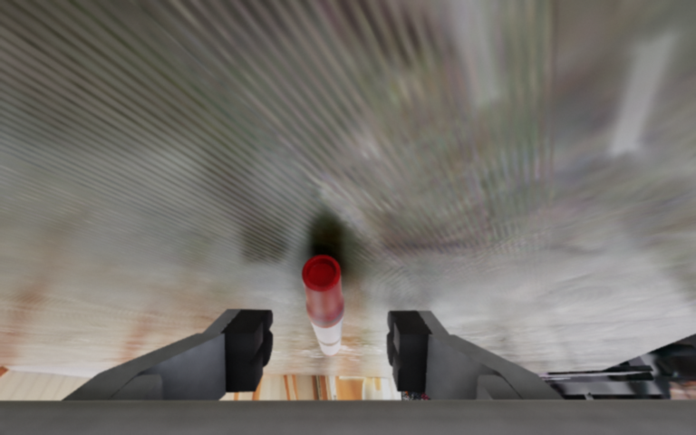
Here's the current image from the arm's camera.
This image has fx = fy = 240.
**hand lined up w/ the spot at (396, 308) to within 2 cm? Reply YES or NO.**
NO.

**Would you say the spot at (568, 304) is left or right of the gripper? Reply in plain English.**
Going by the photo, right.

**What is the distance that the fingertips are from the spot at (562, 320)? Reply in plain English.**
I estimate 15.5 cm.

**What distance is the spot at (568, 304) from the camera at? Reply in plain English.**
Around 11.9 cm.

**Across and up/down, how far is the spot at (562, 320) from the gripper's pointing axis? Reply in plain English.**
You'd move 14.2 cm right and 3.0 cm down.

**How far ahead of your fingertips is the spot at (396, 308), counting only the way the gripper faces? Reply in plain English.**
3.1 cm forward.

